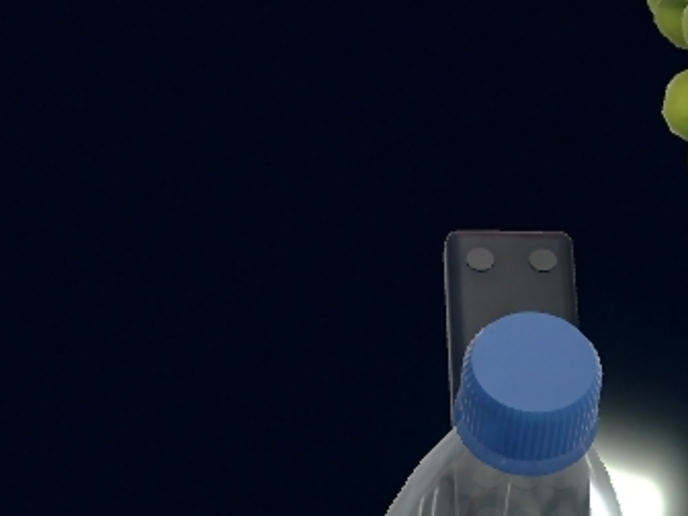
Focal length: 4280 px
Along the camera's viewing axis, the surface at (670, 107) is 1.25 metres out.
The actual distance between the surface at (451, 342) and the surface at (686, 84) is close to 0.11 metres.
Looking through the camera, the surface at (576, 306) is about 1.22 metres away.
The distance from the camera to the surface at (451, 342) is 1.21 metres.
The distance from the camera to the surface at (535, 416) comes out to 0.92 metres.
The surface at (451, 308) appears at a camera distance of 1.22 metres.
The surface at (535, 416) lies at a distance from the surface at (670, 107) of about 0.34 metres.
